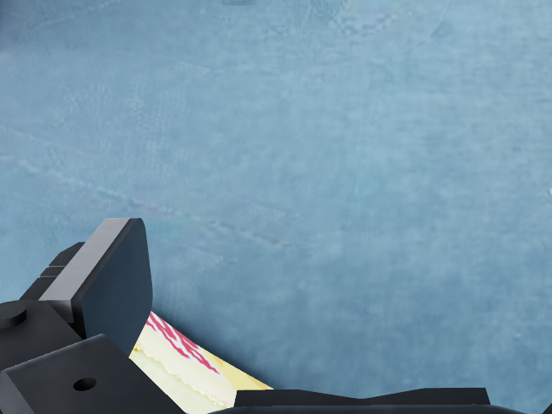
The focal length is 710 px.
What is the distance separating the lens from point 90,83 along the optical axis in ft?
1.311

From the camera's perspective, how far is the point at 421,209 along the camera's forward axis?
0.370m

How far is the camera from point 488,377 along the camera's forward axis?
354 millimetres

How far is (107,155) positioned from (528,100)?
231 millimetres

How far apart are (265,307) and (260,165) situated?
2.98 inches

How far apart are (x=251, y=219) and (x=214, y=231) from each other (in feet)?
0.068

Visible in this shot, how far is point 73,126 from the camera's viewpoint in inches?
15.62

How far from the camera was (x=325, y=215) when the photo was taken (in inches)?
14.76

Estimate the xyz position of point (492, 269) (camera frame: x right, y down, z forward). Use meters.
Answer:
(0.113, 0.032, 0.362)

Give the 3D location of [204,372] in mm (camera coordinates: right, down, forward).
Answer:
(-33, 76, 332)

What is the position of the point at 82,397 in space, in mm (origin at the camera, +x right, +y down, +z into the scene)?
(-21, 21, 79)

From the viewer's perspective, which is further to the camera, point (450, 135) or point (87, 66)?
point (87, 66)

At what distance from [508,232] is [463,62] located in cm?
9.6

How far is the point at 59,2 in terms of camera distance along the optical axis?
1.340 feet

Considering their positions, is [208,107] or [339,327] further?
[208,107]

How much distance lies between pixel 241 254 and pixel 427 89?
0.441 feet

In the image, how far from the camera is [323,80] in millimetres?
386

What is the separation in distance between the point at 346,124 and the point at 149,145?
0.108m

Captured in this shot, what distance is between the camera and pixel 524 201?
365 millimetres

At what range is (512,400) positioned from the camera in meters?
0.351
